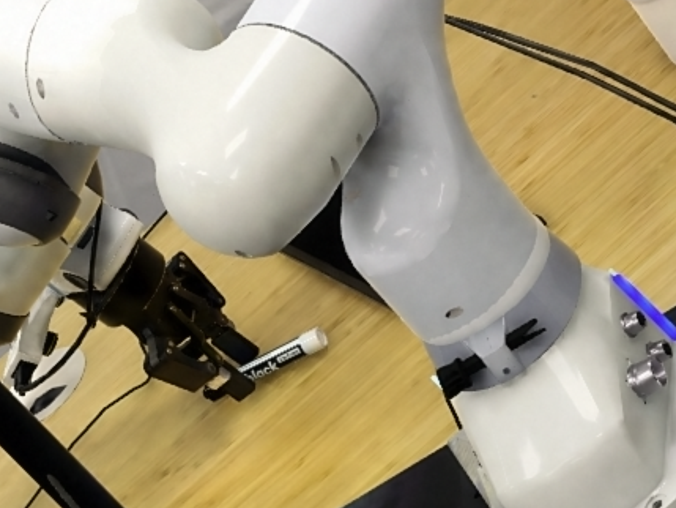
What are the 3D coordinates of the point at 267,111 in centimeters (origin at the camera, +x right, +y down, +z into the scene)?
(-4.4, -8.9, 268.3)

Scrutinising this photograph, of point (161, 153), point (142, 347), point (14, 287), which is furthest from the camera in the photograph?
point (142, 347)

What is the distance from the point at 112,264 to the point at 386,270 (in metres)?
0.69

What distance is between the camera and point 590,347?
9.208 ft

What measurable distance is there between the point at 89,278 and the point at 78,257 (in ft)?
0.13

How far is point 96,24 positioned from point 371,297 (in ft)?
2.62

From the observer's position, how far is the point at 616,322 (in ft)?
9.29

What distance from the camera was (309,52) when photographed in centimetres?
270.5

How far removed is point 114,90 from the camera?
9.145ft

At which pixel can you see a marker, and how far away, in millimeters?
(270,363), 3585 millimeters

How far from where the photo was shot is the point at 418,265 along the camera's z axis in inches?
109.23

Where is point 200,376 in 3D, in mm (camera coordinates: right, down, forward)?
(-112, 100, 3532)

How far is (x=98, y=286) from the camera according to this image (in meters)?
3.44

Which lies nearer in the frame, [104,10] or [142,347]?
[104,10]

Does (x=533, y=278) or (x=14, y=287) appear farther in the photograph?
(x=14, y=287)

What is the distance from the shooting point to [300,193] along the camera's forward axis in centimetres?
268.9

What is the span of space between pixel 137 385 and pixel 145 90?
96.9 centimetres

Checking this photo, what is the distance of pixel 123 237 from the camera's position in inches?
135.67
